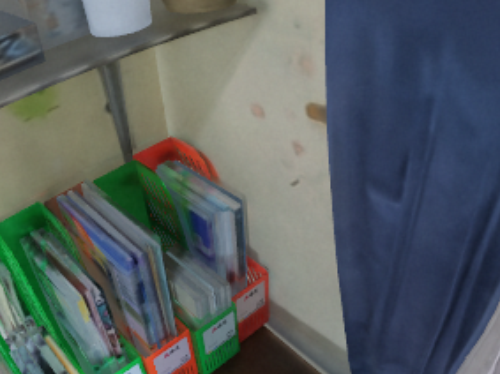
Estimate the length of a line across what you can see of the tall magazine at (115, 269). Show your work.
Physical span ≈ 25.5 cm
Endpoints: (82, 211), (157, 342)
Span in pixels = sqrt((157 - 82)^2 + (342 - 211)^2) = 151 px
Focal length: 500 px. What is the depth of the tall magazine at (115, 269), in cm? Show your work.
Distance from the camera = focal length * physical span / span in pixels = 500 * 25.5 / 151 = 84.4 cm
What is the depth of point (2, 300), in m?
0.80
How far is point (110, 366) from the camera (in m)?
0.86
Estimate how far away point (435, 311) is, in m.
0.49
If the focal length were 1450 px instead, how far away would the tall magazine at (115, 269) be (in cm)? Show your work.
Distance from the camera = focal length * physical span / span in pixels = 1450 * 25.5 / 151 = 244.9 cm
